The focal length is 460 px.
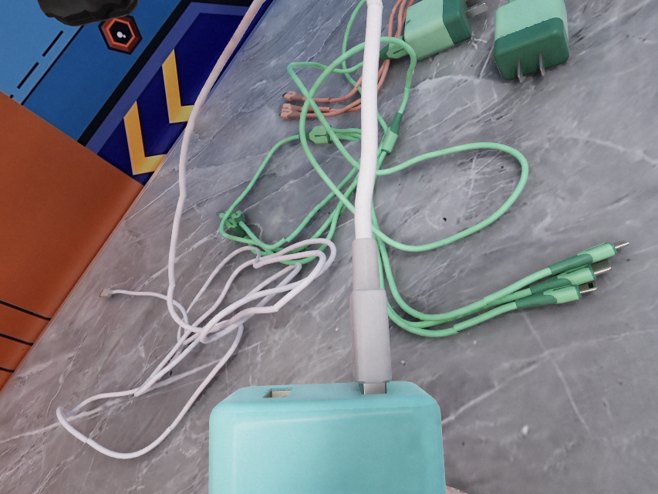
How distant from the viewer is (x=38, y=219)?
538mm

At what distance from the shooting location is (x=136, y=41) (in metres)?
0.556

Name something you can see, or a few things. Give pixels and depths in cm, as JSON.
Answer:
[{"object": "white charging cable", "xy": [265, 260], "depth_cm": 31.2}, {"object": "green plug", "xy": [530, 49], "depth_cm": 27.8}, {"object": "green charging cable", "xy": [232, 220], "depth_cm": 40.1}]

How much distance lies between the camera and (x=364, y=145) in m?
0.098

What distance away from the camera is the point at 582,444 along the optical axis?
0.188 metres

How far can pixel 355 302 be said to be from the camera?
0.086 meters

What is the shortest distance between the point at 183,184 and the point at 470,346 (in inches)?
7.01

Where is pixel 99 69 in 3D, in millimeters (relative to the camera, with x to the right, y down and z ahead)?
(-269, -208, 539)

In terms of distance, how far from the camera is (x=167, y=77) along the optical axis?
590 mm

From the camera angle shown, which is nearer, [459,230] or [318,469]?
[318,469]

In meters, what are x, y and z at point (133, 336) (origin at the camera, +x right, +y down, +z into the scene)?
(-0.176, 0.081, 0.417)

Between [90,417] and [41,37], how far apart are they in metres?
0.398

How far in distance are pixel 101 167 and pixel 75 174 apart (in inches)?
1.19

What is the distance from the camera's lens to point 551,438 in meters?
0.195

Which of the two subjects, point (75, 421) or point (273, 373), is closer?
point (273, 373)

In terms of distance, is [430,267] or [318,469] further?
[430,267]

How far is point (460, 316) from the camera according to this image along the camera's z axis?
0.240 meters

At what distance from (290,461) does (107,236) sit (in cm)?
59.0
